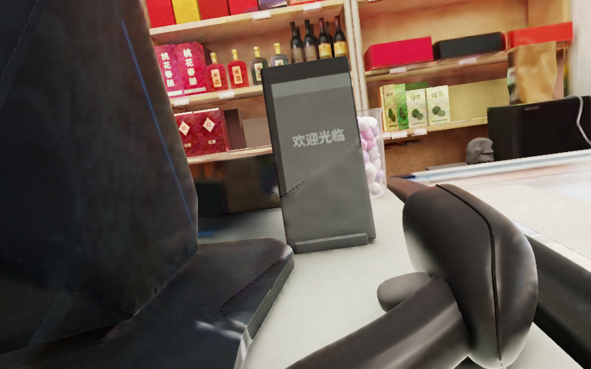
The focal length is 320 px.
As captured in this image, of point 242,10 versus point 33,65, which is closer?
point 33,65

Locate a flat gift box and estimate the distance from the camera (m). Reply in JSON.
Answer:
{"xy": [464, 48], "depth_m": 1.598}

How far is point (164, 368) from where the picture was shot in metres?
0.145

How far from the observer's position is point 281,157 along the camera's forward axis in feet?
0.962

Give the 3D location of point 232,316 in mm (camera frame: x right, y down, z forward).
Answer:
(-34, 72, 179)

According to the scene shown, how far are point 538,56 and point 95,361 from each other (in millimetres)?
1864

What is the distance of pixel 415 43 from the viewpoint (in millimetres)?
1612

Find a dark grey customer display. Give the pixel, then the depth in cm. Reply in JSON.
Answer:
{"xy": [323, 137], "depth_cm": 29.1}

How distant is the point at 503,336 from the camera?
0.367 ft

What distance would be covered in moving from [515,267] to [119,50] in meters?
0.229

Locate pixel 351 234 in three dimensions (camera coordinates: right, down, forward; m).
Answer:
(0.052, 0.045, 0.290)

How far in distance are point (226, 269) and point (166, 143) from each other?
0.342 ft

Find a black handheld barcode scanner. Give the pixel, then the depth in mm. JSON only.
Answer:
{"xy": [474, 282], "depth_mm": 118}

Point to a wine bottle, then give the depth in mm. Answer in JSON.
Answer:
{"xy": [324, 39], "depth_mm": 1700}

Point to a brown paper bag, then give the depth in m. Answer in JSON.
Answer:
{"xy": [530, 72], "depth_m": 1.419}

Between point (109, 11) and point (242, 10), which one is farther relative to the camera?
point (242, 10)

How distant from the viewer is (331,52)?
5.679ft

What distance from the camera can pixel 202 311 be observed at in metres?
0.189

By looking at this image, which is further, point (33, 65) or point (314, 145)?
point (314, 145)

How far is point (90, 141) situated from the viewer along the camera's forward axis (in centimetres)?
14.0

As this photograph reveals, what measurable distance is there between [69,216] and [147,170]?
7.9 cm

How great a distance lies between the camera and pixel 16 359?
17.1cm
